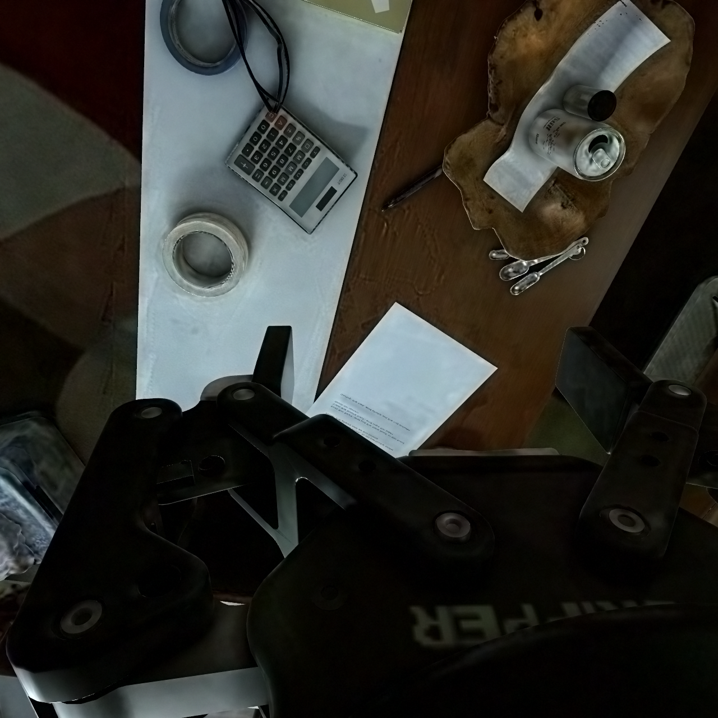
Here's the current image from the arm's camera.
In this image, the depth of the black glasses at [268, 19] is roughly 22.7 inches.
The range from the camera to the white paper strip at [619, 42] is 23.4 inches.
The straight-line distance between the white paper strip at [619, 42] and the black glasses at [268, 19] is 15.9 inches.
